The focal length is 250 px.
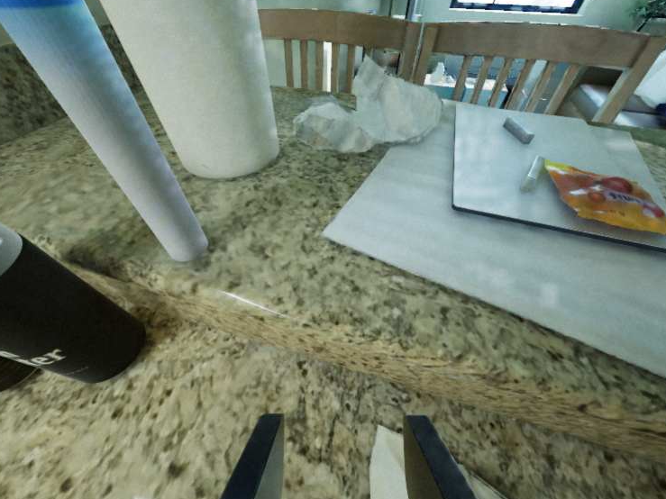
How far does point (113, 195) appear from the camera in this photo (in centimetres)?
29.4

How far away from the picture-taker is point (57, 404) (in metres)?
0.26

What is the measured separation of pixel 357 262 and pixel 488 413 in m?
0.21

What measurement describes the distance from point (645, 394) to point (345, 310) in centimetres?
20.4

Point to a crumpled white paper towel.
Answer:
(418, 109)

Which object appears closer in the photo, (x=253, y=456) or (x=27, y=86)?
(x=253, y=456)

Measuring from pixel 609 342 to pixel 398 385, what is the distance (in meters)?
0.18

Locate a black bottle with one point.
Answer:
[81, 339]

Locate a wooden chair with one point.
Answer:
(574,48)

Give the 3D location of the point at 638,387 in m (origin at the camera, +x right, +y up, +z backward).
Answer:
(0.204, -0.092, -0.168)

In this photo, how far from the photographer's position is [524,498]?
21.9 cm

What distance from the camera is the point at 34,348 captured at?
0.20m

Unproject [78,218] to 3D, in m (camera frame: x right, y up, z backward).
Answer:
(-0.272, 0.034, -0.270)

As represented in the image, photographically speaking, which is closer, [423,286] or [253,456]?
[253,456]

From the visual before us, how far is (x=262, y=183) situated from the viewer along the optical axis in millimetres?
313

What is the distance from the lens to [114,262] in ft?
0.77

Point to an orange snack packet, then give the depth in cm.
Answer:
(622, 207), 23.2 cm

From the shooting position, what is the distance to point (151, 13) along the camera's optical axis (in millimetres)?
196

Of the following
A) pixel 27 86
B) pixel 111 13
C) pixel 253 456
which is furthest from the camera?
pixel 27 86

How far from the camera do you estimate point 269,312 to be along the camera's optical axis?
0.681 ft

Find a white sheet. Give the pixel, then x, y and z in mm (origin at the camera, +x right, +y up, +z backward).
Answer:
[604, 298], at (219, -39, -202)

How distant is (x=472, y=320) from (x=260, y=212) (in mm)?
228

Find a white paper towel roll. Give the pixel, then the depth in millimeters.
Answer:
[186,48], 215 millimeters
